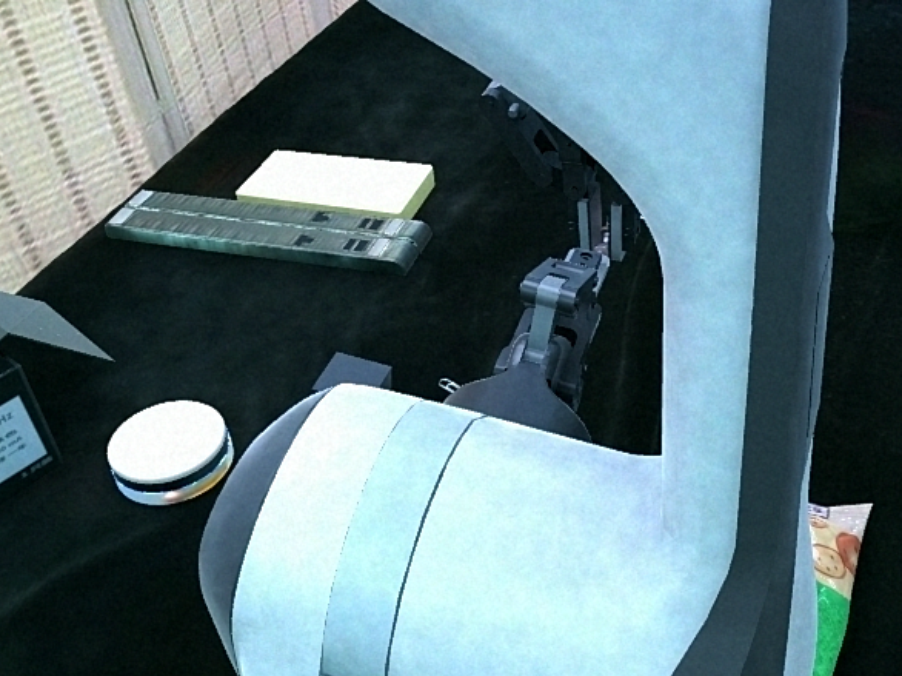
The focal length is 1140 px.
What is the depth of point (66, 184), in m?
1.242
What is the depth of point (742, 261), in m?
0.239
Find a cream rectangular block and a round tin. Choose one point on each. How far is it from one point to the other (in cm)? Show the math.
Cream rectangular block: pixel (334, 174), depth ≈ 97.7 cm
Round tin: pixel (191, 493), depth ≈ 70.7 cm
Difference across the image ≈ 24.8 cm
Depth difference = 97.7 − 70.7 = 27.0 cm
Total distance = √(difference across the image² + depth difference²) = √(24.8² + 27.0²) = 36.7 cm
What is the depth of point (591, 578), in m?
0.300
